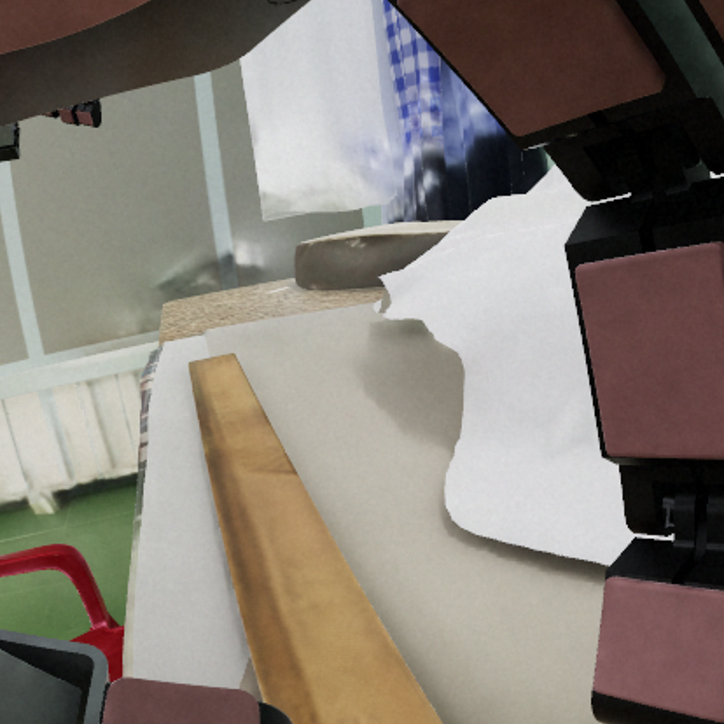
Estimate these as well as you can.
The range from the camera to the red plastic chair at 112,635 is 1024 mm.
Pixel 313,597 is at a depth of 184 mm.
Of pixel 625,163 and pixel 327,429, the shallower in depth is pixel 625,163.
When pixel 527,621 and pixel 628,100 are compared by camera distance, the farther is pixel 527,621.
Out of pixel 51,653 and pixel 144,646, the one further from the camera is pixel 144,646.
